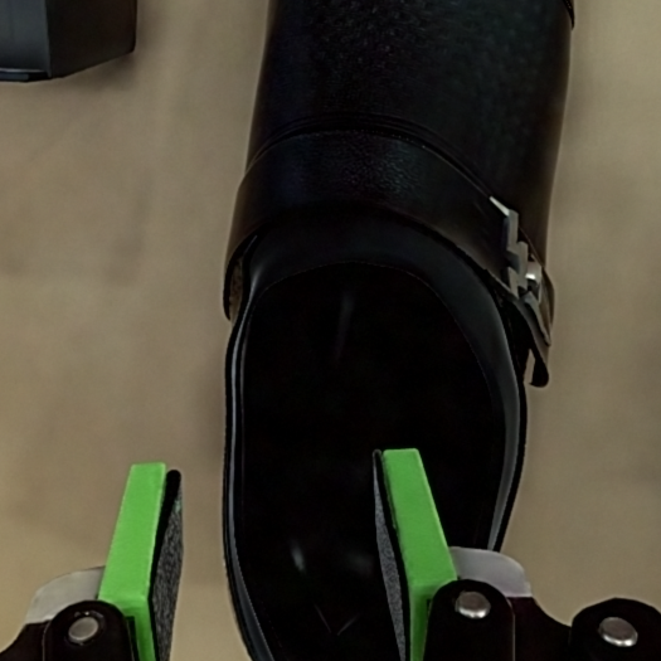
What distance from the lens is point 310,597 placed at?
242mm

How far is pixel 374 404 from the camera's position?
9.47 inches

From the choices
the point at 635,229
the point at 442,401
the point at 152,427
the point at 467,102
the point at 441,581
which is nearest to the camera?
the point at 441,581

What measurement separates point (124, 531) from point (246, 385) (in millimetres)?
93

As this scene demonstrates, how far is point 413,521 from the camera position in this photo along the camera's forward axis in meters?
0.14

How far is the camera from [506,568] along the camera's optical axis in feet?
0.44

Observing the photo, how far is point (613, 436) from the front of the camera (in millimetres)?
270

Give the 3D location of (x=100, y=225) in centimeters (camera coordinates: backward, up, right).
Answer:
(-26.6, 3.6, -7.9)

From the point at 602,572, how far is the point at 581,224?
0.381ft

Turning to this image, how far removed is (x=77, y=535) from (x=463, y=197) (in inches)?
7.55

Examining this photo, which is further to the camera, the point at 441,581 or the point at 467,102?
the point at 467,102

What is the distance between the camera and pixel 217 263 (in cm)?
26.7

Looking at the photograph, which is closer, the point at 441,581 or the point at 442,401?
the point at 441,581

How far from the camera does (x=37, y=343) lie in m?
0.28

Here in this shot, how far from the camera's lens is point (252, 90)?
255 mm

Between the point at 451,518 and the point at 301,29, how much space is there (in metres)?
0.14

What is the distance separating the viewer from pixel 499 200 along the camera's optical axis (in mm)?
195

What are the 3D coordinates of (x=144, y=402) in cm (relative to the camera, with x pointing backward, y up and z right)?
(-27.7, -2.5, -6.5)

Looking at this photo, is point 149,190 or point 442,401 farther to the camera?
point 149,190

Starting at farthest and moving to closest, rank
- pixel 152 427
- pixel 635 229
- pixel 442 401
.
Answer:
pixel 152 427 > pixel 635 229 > pixel 442 401

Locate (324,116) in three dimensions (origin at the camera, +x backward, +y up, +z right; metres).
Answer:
(-0.182, 0.049, -0.002)

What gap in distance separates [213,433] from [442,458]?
8.4 cm

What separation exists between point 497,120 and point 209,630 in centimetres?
20.3
